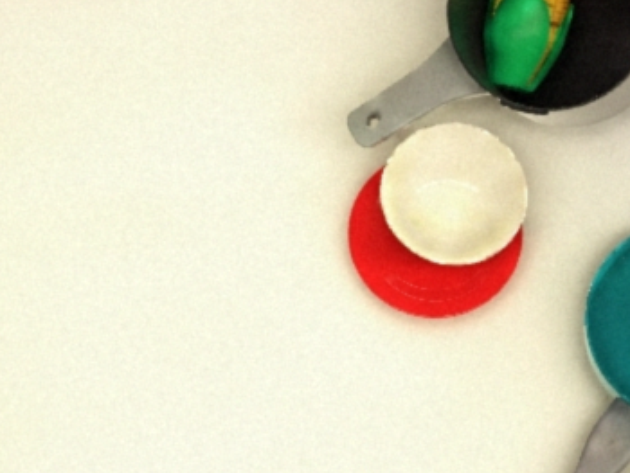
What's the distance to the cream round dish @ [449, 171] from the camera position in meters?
About 1.45 m
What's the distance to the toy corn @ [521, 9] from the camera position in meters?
About 1.42 m
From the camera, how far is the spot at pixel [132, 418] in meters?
About 1.43 m
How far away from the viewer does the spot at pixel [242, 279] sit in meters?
About 1.44 m
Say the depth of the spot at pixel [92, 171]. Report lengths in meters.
About 1.46 m
